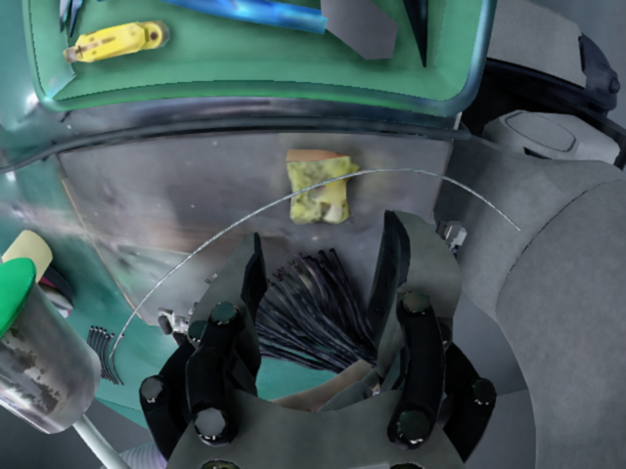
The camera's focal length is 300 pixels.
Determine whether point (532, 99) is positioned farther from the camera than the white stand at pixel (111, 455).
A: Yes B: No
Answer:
A: Yes
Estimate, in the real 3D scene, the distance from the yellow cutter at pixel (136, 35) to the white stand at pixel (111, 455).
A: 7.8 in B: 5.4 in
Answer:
A: 7.8 in
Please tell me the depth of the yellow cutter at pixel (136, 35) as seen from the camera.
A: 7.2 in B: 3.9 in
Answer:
B: 3.9 in
